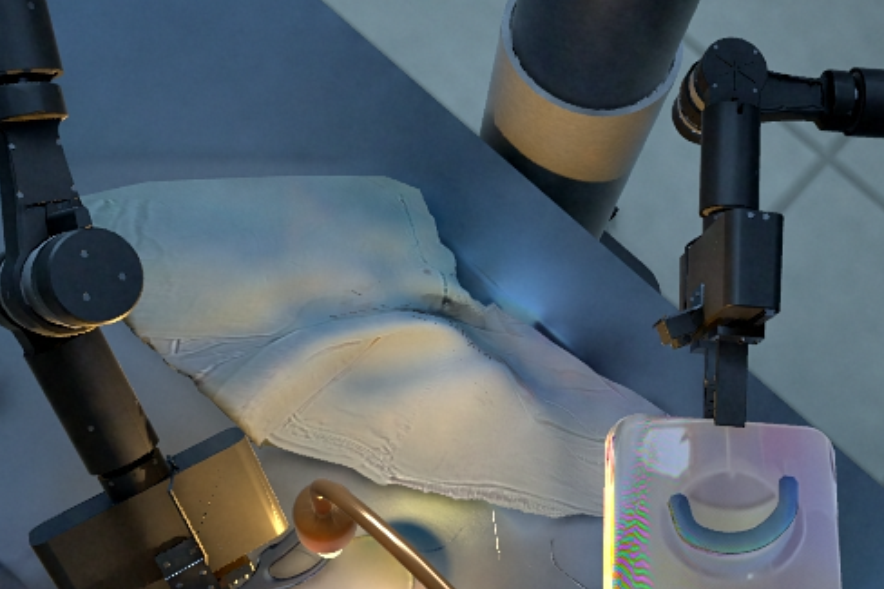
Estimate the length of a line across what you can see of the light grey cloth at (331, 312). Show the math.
Real span ≈ 46.4 cm
Edge pixels: (186, 179), (557, 518)
Apparent span = sqrt((557 - 186)^2 + (518 - 179)^2) = 503 px
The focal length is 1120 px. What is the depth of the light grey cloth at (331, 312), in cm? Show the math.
Distance = focal length * real span / apparent span = 1120 * 46.4 / 503 = 103.3 cm
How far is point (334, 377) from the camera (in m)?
1.003
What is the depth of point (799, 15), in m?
2.196
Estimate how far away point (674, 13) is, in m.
0.938
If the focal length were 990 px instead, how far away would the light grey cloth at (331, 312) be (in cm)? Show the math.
Distance = focal length * real span / apparent span = 990 * 46.4 / 503 = 91.3 cm
